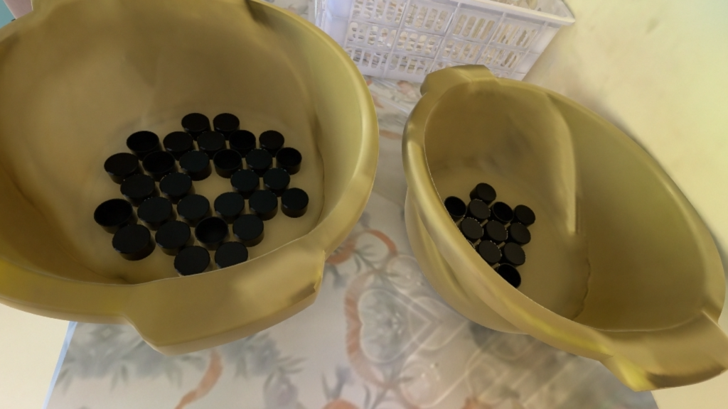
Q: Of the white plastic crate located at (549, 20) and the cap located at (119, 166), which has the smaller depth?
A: The cap.
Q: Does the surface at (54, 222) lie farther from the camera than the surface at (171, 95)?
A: No.
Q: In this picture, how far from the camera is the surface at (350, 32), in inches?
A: 26.1in.
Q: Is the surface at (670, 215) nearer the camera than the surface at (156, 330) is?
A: No.
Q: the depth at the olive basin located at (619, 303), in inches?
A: 15.2in.
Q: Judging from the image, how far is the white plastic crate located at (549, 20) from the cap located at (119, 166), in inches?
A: 26.7in.
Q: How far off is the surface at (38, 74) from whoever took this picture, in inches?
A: 12.4in.
